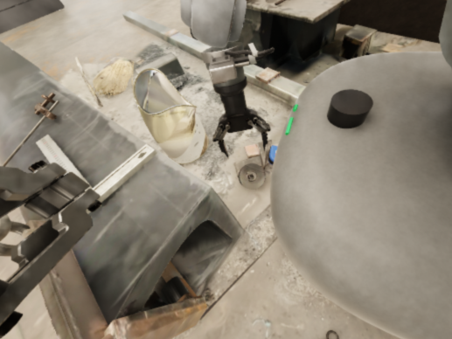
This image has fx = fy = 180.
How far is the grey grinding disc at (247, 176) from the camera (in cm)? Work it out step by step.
True span ≈ 8.1 cm
Opposite edges: (238, 176), (265, 176)
Span in pixels = 265 - 238 = 27 px
Depth = focal length · true span / span in pixels = 180 · 8.1 / 27 = 54.0 cm
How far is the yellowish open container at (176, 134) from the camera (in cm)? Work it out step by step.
True span ≈ 14.2 cm
Opposite edges: (148, 129), (189, 102)
Span in pixels = √((189 - 148)² + (129 - 102)²) = 49 px
Depth = focal length · true span / span in pixels = 180 · 14.2 / 49 = 52.2 cm
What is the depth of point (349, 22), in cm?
96.5
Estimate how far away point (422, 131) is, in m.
0.267
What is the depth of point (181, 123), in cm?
52.4
